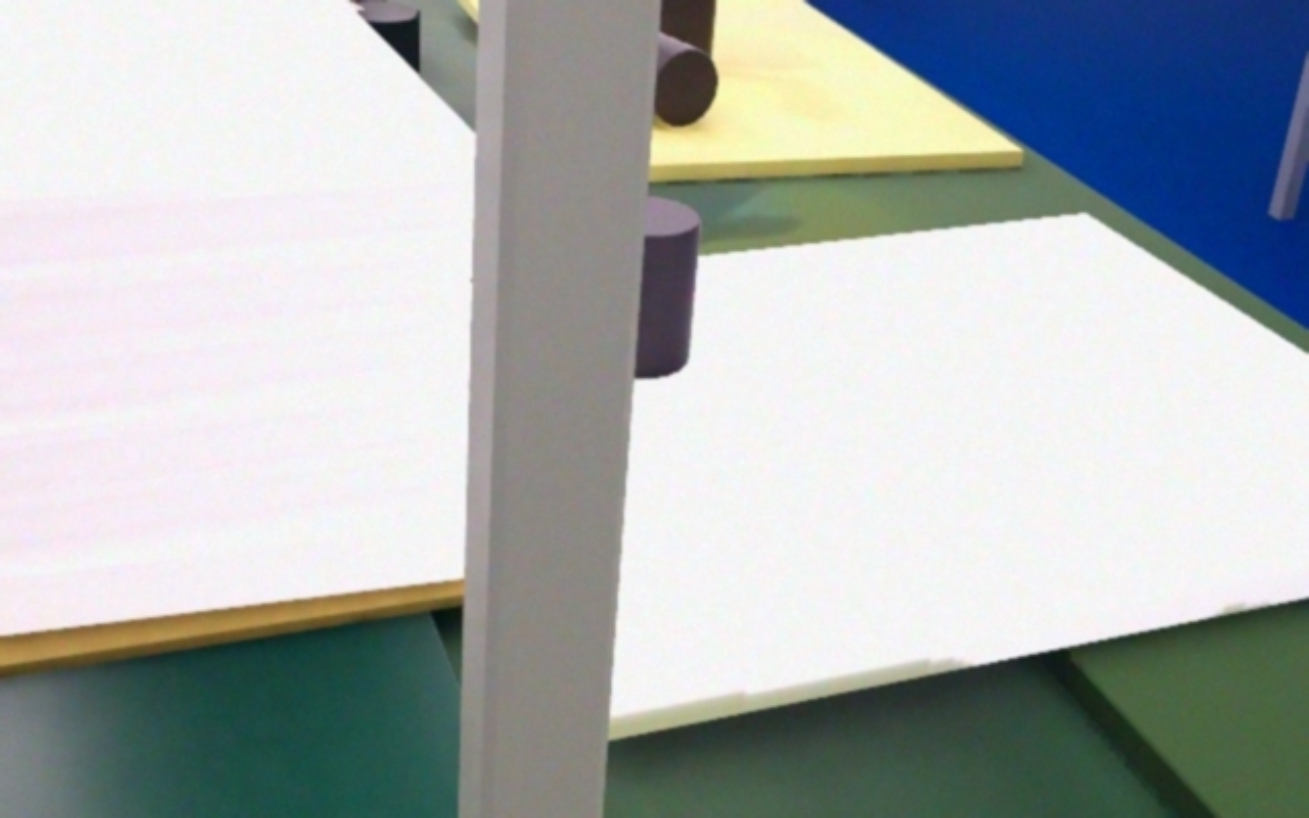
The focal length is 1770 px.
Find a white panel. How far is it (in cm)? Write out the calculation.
Location: (279, 544)
Endpoints: (227, 517), (238, 606)
Size in pixels = sqrt((238 - 227)^2 + (606 - 517)^2) = 90 px
Actual size: about 4.6 cm
Distance = focal length * actual size / size in pixels = 1770 * 4.6 / 90 = 90.5 cm
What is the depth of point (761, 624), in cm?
89.7
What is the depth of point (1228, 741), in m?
0.876
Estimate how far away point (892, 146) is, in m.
1.620
